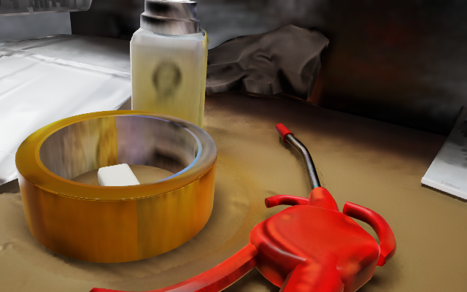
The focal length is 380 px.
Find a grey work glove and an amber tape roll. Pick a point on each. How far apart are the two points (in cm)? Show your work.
Grey work glove: at (273, 71), depth ≈ 41.8 cm
Amber tape roll: at (87, 236), depth ≈ 17.3 cm
Difference in the image plane ≈ 16.7 cm
Depth difference = 41.8 - 17.3 = 24.5 cm
Straight-line distance = √(difference in the image plane² + depth difference²) = √(16.7² + 24.5²) = 29.7 cm
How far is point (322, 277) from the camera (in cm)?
15.2
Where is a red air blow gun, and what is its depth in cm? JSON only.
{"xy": [331, 250], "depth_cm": 16.9}
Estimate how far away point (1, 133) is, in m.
0.251
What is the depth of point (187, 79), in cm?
26.3
